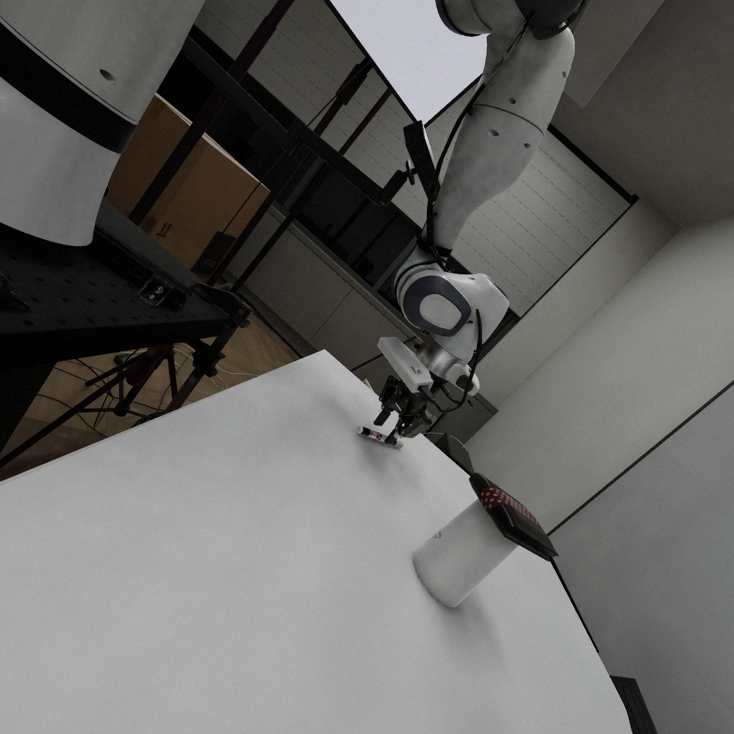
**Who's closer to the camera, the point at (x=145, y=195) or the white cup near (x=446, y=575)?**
Going with the white cup near (x=446, y=575).

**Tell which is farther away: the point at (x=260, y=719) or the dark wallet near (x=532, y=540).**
The dark wallet near (x=532, y=540), it's more distant.

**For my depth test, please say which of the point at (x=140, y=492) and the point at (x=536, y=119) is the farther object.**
The point at (x=536, y=119) lies farther out.

